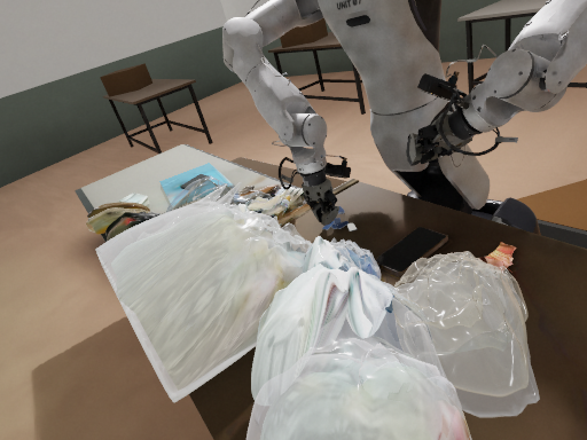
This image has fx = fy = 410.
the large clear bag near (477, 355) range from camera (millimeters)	551
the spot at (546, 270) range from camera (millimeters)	758
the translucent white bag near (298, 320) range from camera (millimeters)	588
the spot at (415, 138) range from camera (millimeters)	803
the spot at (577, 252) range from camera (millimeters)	778
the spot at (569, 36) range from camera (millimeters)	591
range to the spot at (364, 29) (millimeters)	1017
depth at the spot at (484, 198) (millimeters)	1482
